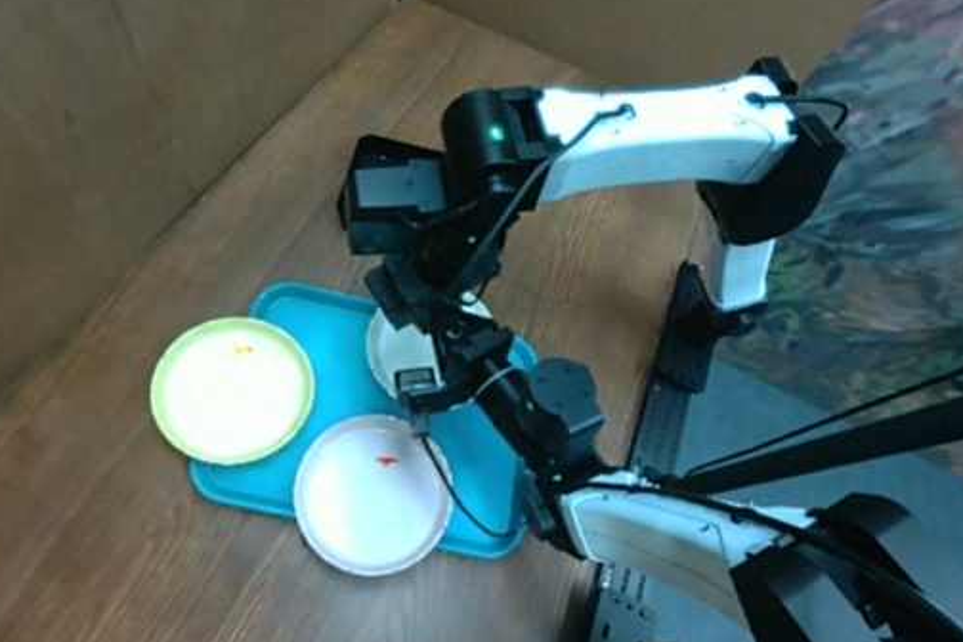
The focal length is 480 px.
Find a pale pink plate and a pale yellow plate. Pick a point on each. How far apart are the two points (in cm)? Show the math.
Pale pink plate: pixel (396, 505), depth ≈ 57.9 cm
Pale yellow plate: pixel (226, 388), depth ≈ 60.7 cm
Offset across the image ≈ 25.5 cm
Depth offset = 60.7 - 57.9 = 2.8 cm
Distance = √(offset across the image² + depth offset²) = √(25.5² + 2.8²) = 25.7 cm
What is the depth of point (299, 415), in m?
0.620
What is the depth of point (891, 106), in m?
0.896
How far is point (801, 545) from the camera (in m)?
0.238
